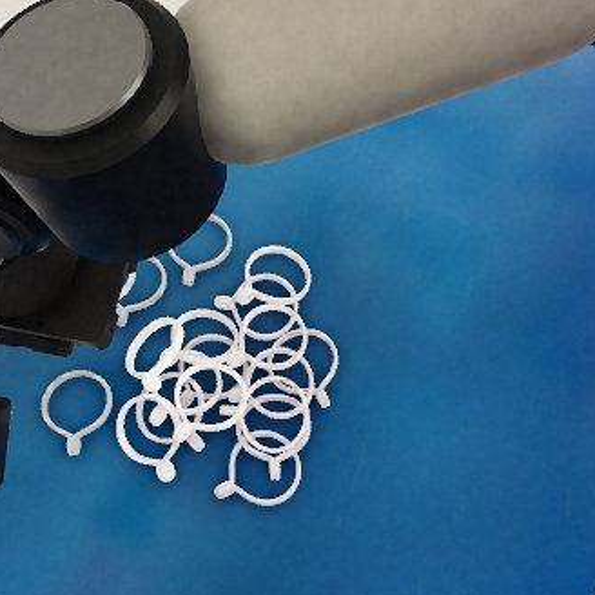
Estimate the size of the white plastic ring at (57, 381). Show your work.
Physical span ≈ 4.3 cm
Opposite edges: (54, 431), (98, 375)
Span in the image = √((98 − 54)² + (431 − 375)²) = 71 px
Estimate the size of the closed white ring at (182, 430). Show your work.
Physical span ≈ 4.3 cm
Opposite edges: (174, 401), (246, 404)
Span in the image = √((246 − 174)² + (404 − 401)²) = 72 px
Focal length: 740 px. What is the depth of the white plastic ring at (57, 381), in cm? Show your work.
Distance = focal length × physical span ÷ span in the image = 740 × 4.3 ÷ 71 = 44.8 cm
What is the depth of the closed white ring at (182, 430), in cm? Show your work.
Distance = focal length × physical span ÷ span in the image = 740 × 4.3 ÷ 72 = 44.2 cm
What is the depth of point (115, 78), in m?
0.188
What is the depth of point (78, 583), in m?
0.433
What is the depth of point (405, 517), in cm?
42.9
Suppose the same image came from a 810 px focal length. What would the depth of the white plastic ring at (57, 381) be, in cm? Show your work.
Distance = focal length × physical span ÷ span in the image = 810 × 4.3 ÷ 71 = 49.1 cm
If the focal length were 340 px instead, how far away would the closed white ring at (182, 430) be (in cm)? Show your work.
Distance = focal length × physical span ÷ span in the image = 340 × 4.3 ÷ 72 = 20.3 cm
